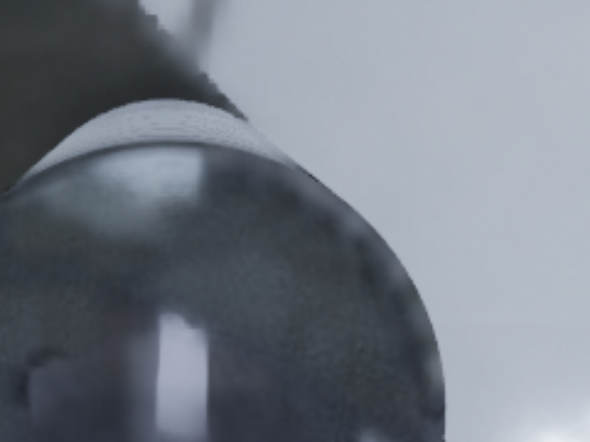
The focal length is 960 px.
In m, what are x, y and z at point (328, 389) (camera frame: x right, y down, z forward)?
(0.005, 0.026, 0.152)

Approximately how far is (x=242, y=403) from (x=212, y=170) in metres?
0.04

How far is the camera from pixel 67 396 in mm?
147

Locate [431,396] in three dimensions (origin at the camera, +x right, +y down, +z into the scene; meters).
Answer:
(0.020, 0.026, 0.154)

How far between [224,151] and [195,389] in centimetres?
3.7

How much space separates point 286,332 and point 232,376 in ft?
0.04

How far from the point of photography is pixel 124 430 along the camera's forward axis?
14.9cm

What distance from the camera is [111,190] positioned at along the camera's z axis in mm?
143

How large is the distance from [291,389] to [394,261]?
25 mm

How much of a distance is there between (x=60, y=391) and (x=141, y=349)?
1.4cm

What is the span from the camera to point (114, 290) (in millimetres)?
145

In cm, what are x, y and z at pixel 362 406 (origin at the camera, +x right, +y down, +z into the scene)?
(1.0, 2.8, 15.3)

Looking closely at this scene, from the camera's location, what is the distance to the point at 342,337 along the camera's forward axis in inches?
5.95

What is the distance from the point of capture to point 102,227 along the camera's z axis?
0.14 m

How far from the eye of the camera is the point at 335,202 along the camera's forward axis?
0.15m

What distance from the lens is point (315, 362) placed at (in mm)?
151

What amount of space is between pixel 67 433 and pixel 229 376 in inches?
1.04

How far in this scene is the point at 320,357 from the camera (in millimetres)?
151
